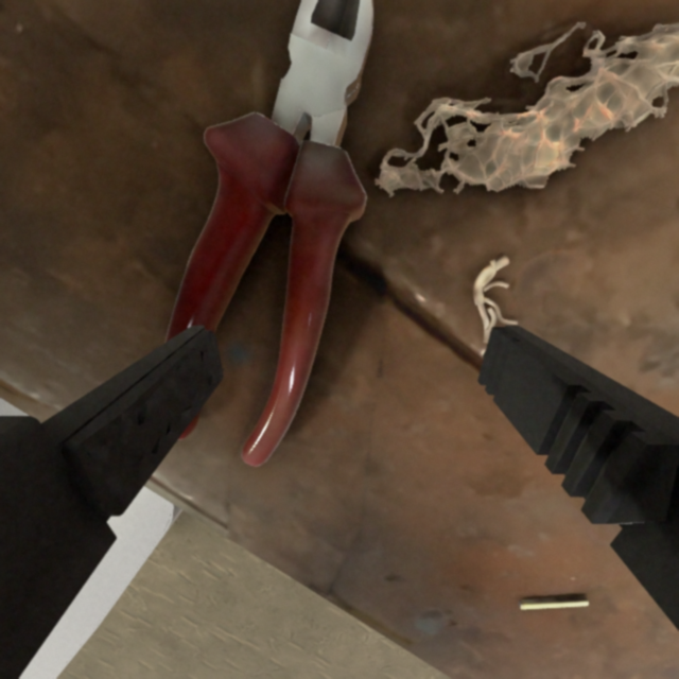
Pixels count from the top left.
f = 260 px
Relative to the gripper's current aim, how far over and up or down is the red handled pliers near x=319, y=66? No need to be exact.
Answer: That's 0.01 m left and 0.07 m up.
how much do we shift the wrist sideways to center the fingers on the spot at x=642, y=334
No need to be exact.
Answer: It's 0.12 m right.
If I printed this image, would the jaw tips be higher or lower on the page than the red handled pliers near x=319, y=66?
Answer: In the image, the jaw tips appear lower than the red handled pliers near x=319, y=66.
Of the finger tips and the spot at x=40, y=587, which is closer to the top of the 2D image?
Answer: The finger tips are closer to the top edge than the spot at x=40, y=587.
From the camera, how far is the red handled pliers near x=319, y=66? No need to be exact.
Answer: 0.07 m, roughly.
